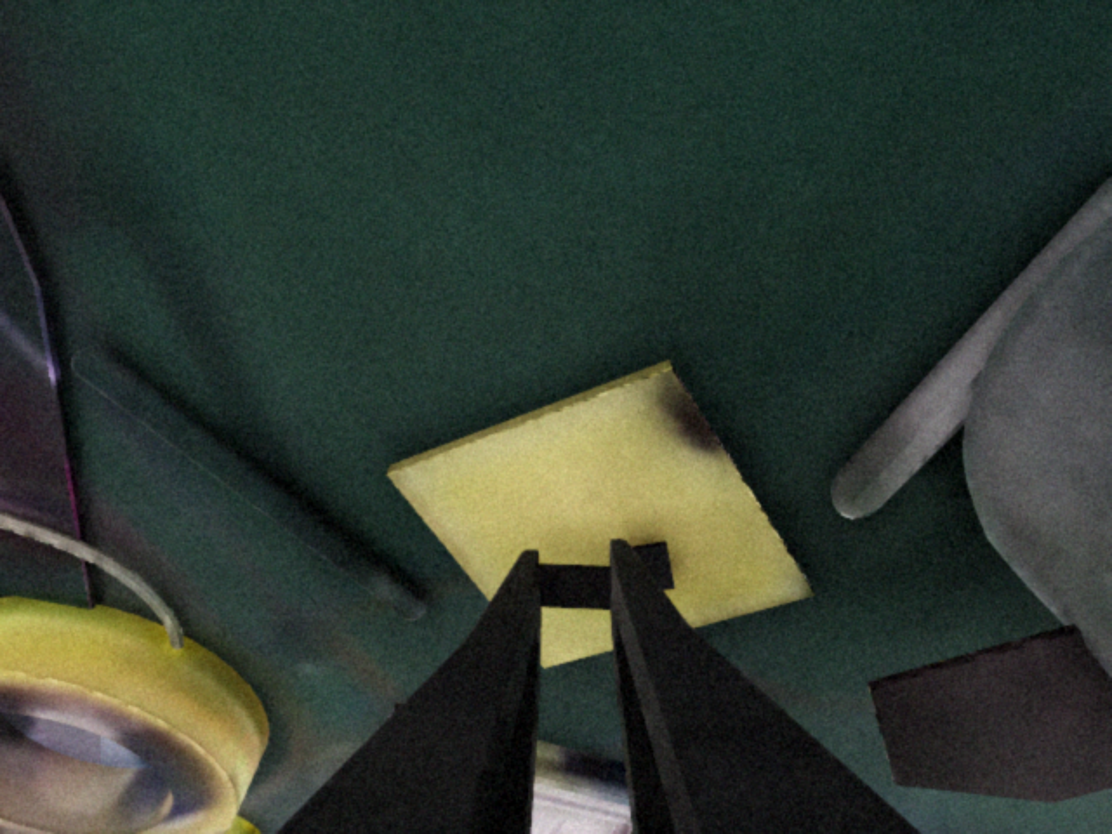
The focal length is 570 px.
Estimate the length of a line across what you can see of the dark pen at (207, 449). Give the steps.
Real span ≈ 9.2 cm
Opposite edges: (76, 352), (425, 610)
Span in the image = √((425 − 76)² + (610 − 352)²) = 434 px
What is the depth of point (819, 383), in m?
0.117
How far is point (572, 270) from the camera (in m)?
0.105
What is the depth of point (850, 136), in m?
0.094
